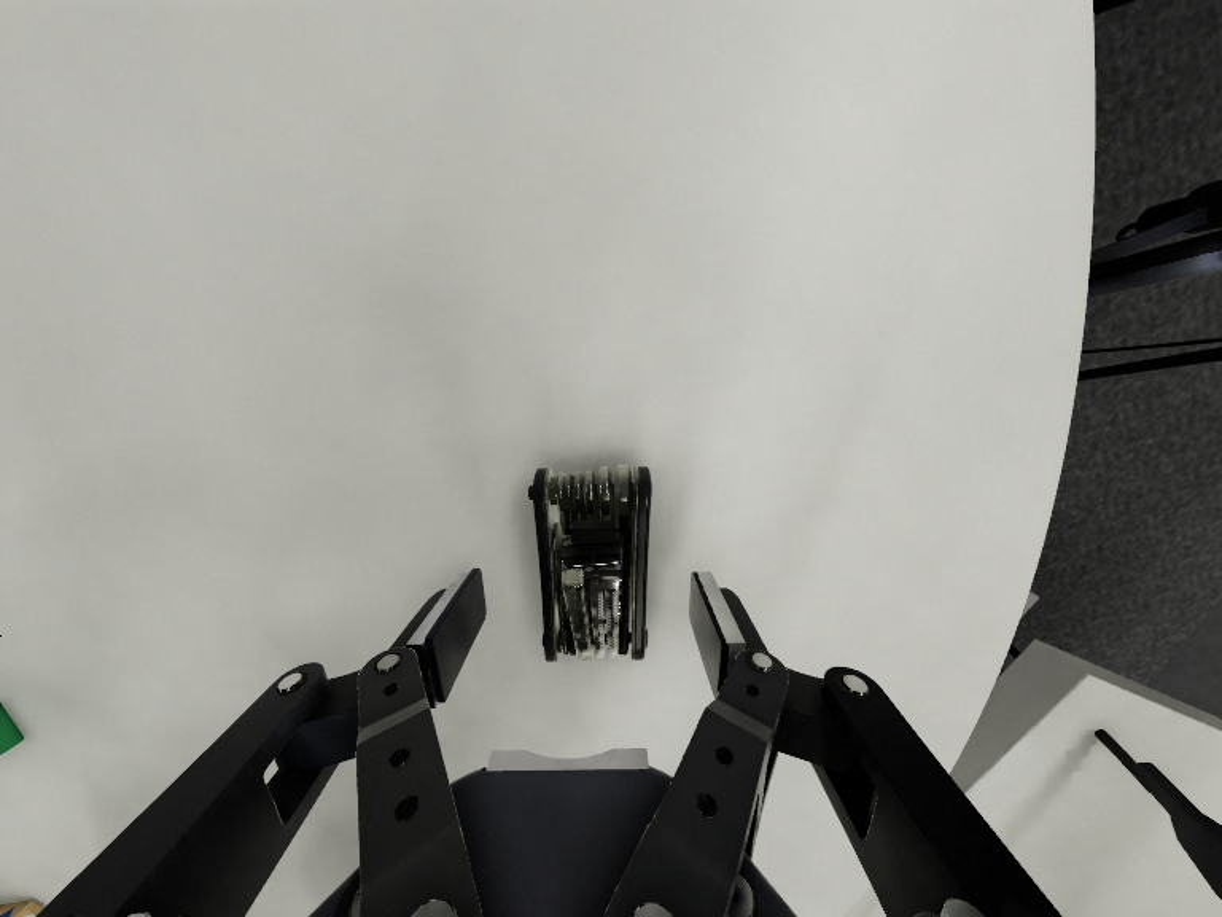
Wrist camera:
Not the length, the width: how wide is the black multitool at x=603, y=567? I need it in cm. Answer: 4.0 cm
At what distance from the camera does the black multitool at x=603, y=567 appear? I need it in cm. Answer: 12.7 cm
